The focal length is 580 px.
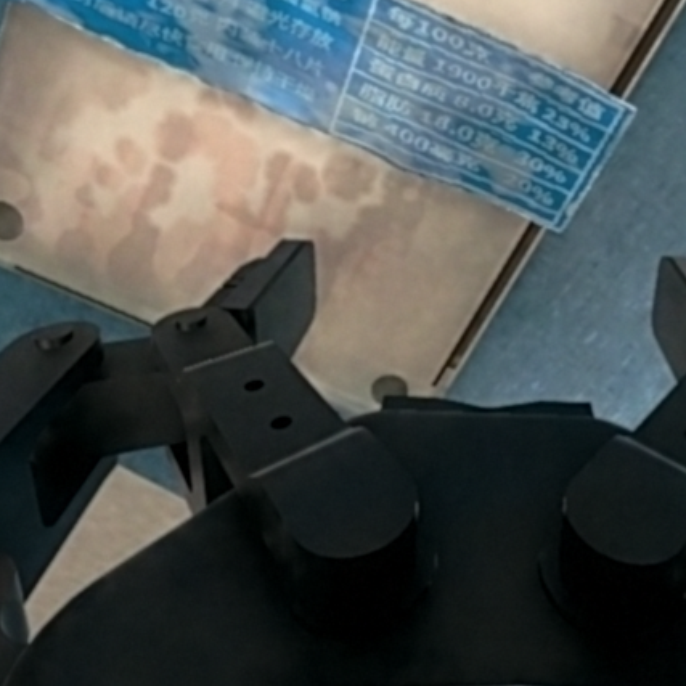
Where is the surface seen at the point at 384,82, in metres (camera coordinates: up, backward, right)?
(0.071, -0.150, 0.011)

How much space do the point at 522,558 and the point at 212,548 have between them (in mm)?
32

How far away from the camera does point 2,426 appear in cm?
9.3

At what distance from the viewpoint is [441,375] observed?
0.262 metres

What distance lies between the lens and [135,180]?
242 millimetres

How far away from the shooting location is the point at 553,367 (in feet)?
0.853

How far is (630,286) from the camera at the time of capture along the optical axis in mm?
231

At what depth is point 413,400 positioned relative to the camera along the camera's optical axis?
9.1cm

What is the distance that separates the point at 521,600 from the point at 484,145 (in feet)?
0.393

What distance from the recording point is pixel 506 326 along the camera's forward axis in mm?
254

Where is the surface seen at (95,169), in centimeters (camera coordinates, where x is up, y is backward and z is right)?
(6.9, -24.3, -8.7)

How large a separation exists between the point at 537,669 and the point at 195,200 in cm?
21.4

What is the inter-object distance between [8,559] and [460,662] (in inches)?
2.07

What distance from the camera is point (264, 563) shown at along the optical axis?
0.233 ft

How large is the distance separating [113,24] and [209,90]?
0.189 ft

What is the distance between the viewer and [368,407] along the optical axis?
27.7 centimetres

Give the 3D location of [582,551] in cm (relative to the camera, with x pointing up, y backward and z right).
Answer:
(-1.9, -5.7, 2.3)
